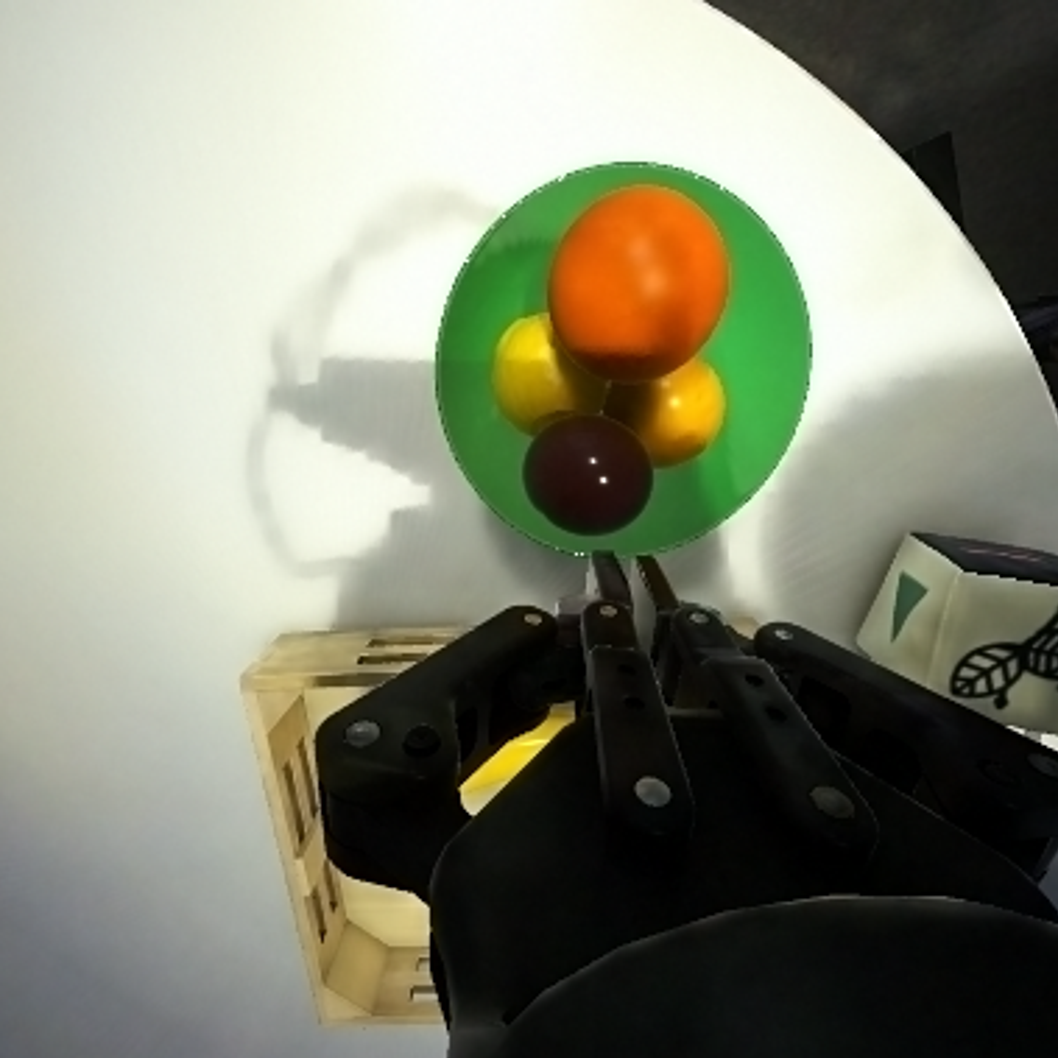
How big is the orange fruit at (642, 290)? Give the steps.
Real size ≈ 6.8 cm
Opposite edges: (572, 220), (700, 348)
Apparent size = √((700 - 572)² + (348 - 220)²) = 181 px
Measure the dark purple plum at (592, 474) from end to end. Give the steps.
Real size ≈ 5.7 cm
Opposite edges: (522, 474), (653, 474)
Apparent size = 653 - 522 = 131 px
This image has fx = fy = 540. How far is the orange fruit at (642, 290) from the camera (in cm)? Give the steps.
Depth = focal length × real size / apparent size = 540 × 6.8 / 181 = 20.3 cm
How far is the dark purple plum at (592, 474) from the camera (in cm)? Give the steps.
Depth = focal length × real size / apparent size = 540 × 5.7 / 131 = 23.5 cm
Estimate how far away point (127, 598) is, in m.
0.341
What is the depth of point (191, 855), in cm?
40.3
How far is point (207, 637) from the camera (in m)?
0.349
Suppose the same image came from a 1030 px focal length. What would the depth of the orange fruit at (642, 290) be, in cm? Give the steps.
Depth = focal length × real size / apparent size = 1030 × 6.8 / 181 = 38.7 cm
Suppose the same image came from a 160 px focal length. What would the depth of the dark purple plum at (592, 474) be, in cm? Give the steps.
Depth = focal length × real size / apparent size = 160 × 5.7 / 131 = 7.0 cm
